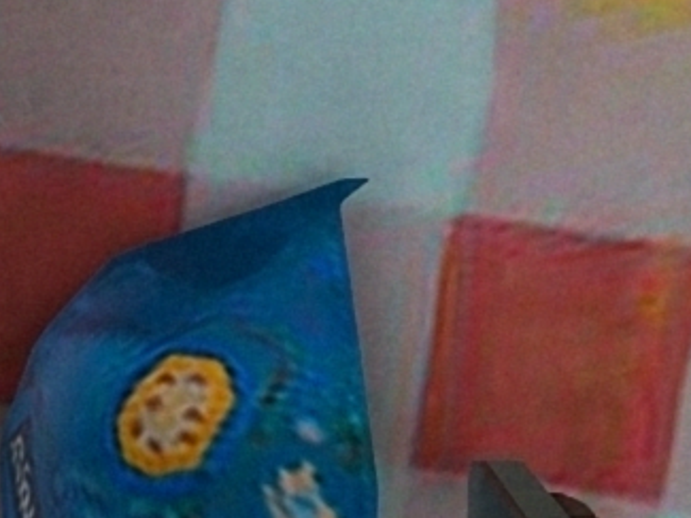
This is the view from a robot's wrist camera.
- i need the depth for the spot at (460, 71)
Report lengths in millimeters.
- 221 millimeters, roughly.
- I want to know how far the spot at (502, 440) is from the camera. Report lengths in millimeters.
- 229 millimeters or so.
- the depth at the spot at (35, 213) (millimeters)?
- 218 millimeters, roughly.
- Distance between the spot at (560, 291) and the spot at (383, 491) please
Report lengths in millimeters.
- Somewhere around 43 millimeters.
